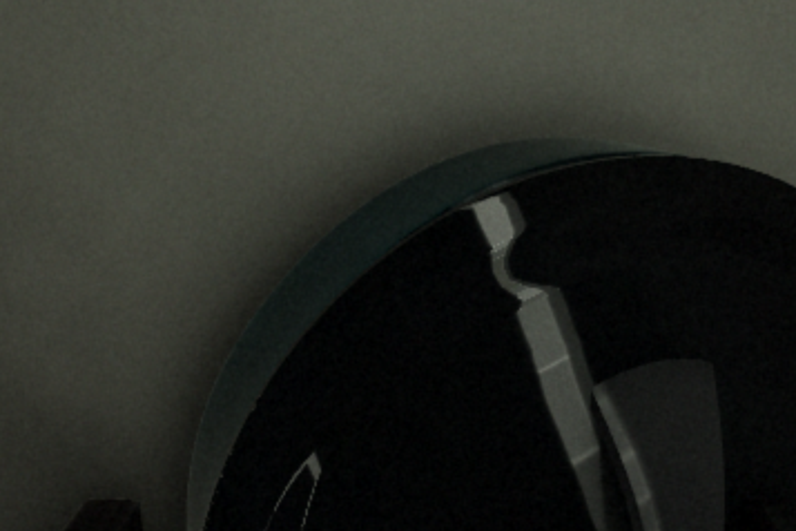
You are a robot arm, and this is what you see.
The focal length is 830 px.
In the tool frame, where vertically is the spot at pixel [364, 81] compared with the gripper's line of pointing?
Roughly 65 mm up.
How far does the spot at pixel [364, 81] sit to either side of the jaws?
Looks like 11 mm to the left.
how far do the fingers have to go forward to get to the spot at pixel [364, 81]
Close to 9 mm.
